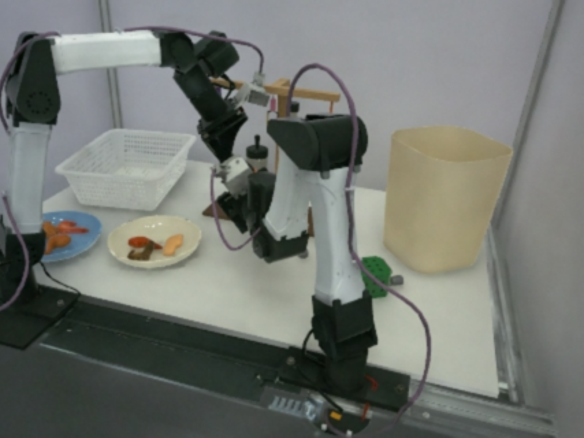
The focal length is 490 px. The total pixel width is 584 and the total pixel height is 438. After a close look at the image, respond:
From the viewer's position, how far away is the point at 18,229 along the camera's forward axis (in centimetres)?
80.3

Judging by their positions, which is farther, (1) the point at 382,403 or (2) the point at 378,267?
(2) the point at 378,267

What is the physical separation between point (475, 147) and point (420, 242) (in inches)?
10.45

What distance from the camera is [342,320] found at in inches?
27.58

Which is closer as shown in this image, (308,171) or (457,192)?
(308,171)

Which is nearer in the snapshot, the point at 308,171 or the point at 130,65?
the point at 308,171

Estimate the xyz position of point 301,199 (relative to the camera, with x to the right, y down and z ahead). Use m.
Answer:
(0.015, -0.031, 0.779)

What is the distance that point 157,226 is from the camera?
1.17m

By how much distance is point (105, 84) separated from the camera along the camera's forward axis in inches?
60.33

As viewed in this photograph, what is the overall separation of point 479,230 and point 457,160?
0.634 feet

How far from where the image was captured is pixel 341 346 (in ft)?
2.39

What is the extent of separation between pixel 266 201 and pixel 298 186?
110 mm

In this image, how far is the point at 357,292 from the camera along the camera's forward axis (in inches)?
28.00

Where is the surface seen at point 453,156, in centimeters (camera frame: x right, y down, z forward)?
(37.8, -14.6, 115.3)

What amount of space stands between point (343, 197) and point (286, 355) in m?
0.30

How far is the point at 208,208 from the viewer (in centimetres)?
126.4

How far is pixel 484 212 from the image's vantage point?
1.02 meters
